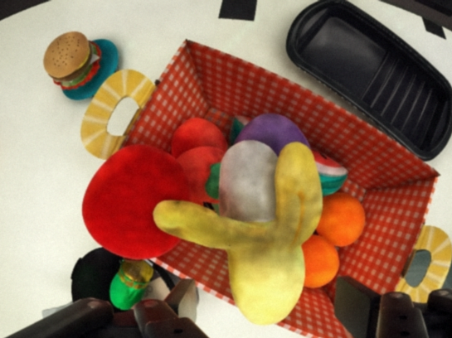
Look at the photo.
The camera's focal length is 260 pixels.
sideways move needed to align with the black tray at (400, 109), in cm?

Right by 20.1 centimeters

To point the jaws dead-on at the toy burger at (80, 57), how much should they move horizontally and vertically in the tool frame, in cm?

Left by 20.8 centimeters; up by 22.6 centimeters

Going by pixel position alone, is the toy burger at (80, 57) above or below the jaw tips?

Above

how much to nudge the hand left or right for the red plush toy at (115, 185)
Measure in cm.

Left by 8.6 centimeters

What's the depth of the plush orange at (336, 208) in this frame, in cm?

Roughly 24.4 centimeters

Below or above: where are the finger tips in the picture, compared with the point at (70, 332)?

Above

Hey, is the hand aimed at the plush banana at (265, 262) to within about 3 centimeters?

Yes

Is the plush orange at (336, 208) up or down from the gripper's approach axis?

Up

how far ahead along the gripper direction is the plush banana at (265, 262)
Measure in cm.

Roughly 0.6 centimeters

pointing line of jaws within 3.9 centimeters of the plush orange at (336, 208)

No

